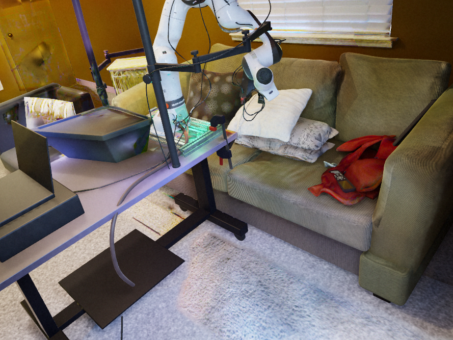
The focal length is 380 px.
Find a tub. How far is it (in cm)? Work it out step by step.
Pixel: (90, 126)
Edge pixels: (39, 126), (149, 138)
Size in the image = √((149 - 39)² + (138 - 126)²) = 111 px
Actual size ≈ 55.3 cm
Distance = focal length · actual size / size in the image = 380 · 55.3 / 111 = 189.3 cm
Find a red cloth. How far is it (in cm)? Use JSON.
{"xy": [361, 165], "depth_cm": 173.7}
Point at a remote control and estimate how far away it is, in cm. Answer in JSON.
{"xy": [346, 188], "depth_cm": 171.7}
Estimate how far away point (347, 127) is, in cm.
216.6
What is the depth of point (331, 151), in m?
2.16
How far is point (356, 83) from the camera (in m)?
2.08
